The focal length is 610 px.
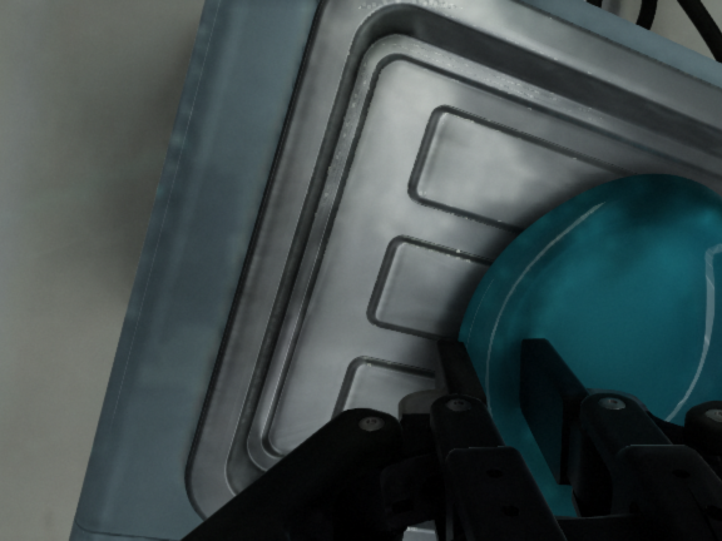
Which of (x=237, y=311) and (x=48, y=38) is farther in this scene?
(x=48, y=38)

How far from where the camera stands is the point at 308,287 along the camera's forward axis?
160 millimetres

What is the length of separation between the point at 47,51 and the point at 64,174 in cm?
6.0

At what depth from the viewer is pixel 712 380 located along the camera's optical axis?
0.190 meters

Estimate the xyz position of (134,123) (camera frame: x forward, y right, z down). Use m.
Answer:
(0.321, -0.118, -0.077)

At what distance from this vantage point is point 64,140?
0.315m

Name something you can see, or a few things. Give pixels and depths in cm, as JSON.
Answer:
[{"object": "light blue toaster oven", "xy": [189, 192], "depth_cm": 14.0}]

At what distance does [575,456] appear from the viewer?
0.422 ft

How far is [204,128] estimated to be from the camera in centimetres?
13.7

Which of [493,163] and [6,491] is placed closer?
[493,163]

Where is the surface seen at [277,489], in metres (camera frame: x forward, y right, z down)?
(0.099, -0.013, 0.035)

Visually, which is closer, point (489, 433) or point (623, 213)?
point (489, 433)

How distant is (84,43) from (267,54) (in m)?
0.216

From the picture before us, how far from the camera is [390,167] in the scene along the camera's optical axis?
0.521 ft

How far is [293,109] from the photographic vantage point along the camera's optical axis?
138mm

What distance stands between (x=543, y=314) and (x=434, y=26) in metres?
0.083

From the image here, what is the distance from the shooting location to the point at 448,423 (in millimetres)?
116

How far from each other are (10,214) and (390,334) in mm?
244
